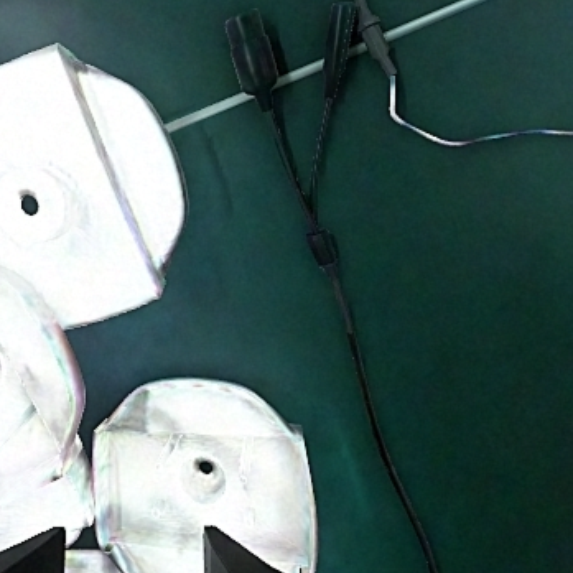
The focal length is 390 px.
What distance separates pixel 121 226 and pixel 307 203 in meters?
0.089

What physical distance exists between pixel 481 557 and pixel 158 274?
24.4cm

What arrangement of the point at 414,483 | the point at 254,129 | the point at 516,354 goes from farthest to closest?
1. the point at 414,483
2. the point at 516,354
3. the point at 254,129

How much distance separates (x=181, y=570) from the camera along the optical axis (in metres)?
0.210

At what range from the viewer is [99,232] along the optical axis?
13.6 centimetres

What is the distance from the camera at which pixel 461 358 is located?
237 millimetres

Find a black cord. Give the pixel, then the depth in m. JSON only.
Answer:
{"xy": [252, 78], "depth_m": 0.155}

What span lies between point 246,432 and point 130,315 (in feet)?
0.267

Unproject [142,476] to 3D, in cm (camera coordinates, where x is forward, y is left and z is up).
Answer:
(21.8, 8.5, -10.1)

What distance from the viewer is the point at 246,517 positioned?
215 millimetres

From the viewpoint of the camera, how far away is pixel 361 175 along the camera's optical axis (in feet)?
0.637

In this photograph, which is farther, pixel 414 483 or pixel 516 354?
pixel 414 483

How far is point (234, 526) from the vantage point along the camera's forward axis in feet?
0.730

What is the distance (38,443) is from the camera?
0.543 ft

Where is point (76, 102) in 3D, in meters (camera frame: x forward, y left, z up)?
(0.119, 0.078, 0.068)

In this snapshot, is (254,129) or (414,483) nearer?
(254,129)

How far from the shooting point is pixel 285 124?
179mm

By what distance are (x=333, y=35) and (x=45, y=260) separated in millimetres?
150
